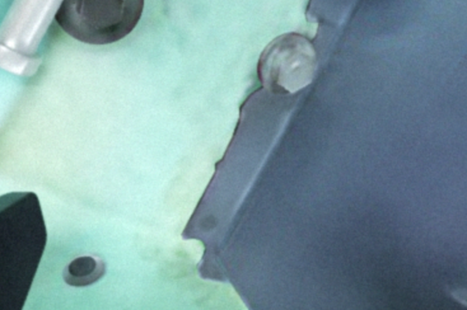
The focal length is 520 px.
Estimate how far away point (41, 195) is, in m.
0.210
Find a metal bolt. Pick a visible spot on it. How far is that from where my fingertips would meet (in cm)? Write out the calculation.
Where the fingertips would meet: at (295, 209), depth ≈ 8.9 cm
Metal bolt: at (280, 56), depth ≈ 21.4 cm
Forward = object depth - fingertip depth = 21.4 - 8.9 = 12.5 cm
Right of the fingertips ≈ 0.6 cm
Down from the fingertips ≈ -4.9 cm
Straight-line distance = √(forward² + right² + down²) = √(12.5² + 0.6² + (-4.9)²) = 13.4 cm
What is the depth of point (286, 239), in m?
0.230
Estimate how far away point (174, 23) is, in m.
0.196
